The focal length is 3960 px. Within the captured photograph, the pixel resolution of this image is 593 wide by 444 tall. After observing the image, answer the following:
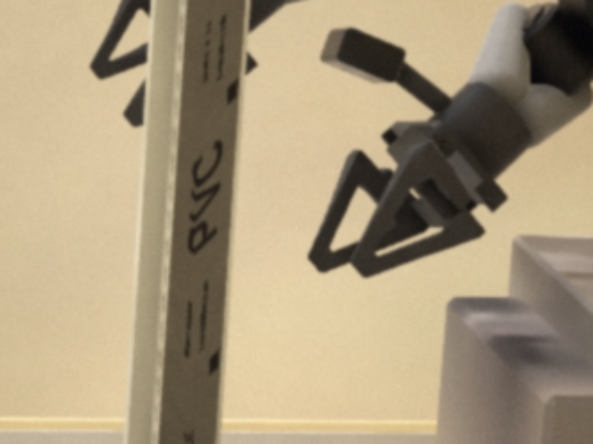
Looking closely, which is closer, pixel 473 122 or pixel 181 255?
pixel 181 255

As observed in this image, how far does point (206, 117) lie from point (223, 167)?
3.1cm

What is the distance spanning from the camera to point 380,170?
2.524m

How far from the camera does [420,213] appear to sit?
252.8cm

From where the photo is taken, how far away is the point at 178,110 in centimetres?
219.2

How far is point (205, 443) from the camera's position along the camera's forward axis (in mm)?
2243

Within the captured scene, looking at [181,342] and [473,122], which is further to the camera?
[473,122]

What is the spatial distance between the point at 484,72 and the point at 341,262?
153 mm

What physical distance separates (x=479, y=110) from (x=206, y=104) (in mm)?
316

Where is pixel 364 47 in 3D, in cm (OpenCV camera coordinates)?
(4.2, -10.8, 244.6)

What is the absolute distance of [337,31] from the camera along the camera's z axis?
246.2 cm

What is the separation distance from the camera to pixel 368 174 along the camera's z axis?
2.520 meters

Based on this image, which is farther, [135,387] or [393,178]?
[393,178]

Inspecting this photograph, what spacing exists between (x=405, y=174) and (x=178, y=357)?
0.821ft

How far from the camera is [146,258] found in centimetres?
224.2

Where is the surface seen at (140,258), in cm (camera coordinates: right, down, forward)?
(-8.8, 2.1, 224.1)

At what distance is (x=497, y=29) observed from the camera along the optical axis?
2.505 metres

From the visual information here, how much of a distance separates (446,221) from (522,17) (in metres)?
0.168

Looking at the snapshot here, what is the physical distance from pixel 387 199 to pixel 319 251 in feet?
0.357

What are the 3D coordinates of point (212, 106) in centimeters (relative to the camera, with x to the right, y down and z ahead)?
(-4.7, -6.4, 219.6)

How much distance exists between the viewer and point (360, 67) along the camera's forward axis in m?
2.446
